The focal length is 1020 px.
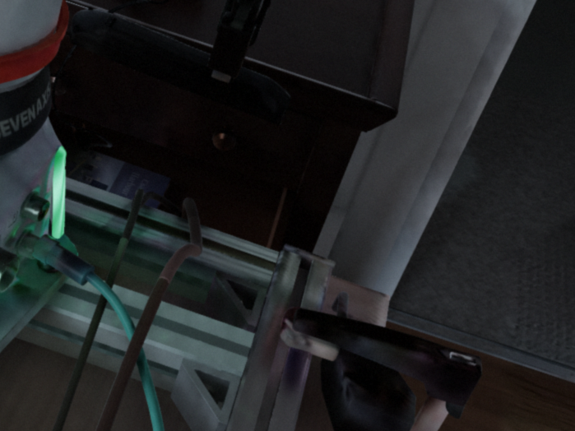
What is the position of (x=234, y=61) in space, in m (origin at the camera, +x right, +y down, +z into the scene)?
(-0.044, -0.128, 0.841)

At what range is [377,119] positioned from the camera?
1034 millimetres

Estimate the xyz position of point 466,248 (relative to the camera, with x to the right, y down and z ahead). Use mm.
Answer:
(351, 65, 2017)

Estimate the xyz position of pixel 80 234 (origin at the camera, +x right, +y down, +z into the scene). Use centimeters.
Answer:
(-14.0, 1.2, 68.9)

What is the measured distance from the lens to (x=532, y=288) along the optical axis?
6.499 ft

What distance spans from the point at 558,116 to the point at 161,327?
2.048 m

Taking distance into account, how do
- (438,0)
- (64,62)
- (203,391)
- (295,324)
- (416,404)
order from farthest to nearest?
1. (416,404)
2. (438,0)
3. (64,62)
4. (295,324)
5. (203,391)

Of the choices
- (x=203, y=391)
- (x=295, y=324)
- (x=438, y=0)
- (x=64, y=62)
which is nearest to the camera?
(x=203, y=391)

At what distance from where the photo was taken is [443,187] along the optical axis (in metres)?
1.627

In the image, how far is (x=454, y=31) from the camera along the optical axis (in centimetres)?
145.5

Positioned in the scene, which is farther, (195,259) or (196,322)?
(195,259)

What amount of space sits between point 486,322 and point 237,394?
4.338 feet

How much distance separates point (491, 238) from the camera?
81.24 inches

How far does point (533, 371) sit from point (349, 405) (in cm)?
125.4

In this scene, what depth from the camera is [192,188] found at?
1213 mm

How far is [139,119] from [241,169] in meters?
0.124

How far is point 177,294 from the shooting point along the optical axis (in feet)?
2.313

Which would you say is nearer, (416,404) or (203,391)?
(203,391)

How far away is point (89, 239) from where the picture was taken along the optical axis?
69.0cm

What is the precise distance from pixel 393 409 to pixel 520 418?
3.791ft

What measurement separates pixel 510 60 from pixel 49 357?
221.4 centimetres

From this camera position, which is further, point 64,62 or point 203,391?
point 64,62

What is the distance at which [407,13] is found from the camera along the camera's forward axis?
3.887ft
